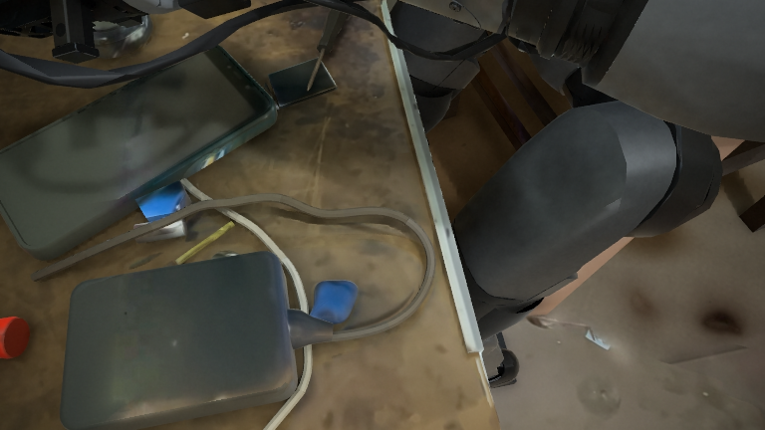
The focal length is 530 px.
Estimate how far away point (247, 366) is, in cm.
24.5
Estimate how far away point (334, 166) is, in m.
0.333
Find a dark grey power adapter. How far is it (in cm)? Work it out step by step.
Location: (235, 331)
Edges: (63, 362), (323, 319)
Size in the image = √((323 - 63)² + (362 - 319)²) = 264 px
True size ≈ 12.0 cm
Depth = focal length · true size / size in the image = 530 · 12.0 / 264 = 24.1 cm
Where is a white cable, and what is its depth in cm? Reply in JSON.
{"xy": [298, 287], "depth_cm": 28.9}
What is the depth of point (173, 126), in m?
0.328
